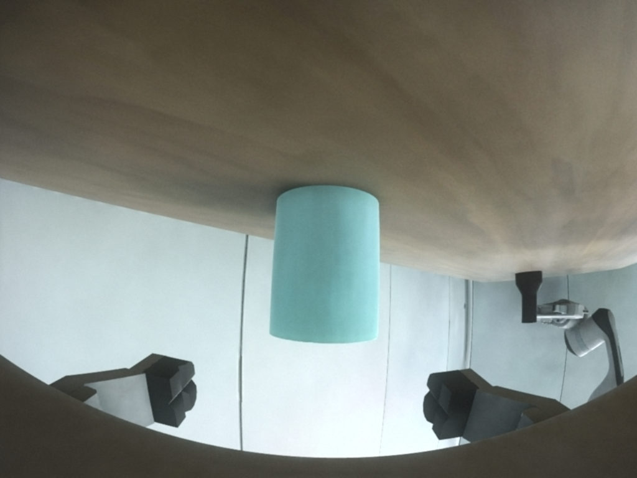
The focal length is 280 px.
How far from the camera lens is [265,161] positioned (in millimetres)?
121

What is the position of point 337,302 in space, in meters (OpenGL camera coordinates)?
(0.009, -0.031, -0.133)

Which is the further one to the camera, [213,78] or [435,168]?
[435,168]

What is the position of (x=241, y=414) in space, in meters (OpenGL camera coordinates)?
(-0.100, -0.227, -0.308)

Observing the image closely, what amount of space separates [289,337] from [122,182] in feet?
0.437

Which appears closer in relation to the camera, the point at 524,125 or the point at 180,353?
the point at 524,125

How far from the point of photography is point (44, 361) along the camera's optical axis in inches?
5.66

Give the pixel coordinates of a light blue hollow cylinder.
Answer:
(308,252)

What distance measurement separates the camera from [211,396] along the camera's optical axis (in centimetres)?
28.0

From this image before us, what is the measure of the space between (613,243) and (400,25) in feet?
1.438

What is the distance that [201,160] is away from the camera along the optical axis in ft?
0.391

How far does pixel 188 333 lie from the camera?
0.272 metres

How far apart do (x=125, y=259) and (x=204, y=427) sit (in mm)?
211

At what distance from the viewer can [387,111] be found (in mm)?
82

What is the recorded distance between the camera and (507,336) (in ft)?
2.876

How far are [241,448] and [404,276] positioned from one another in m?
0.534

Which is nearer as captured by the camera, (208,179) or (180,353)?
(208,179)

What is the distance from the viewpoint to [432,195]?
15.1cm
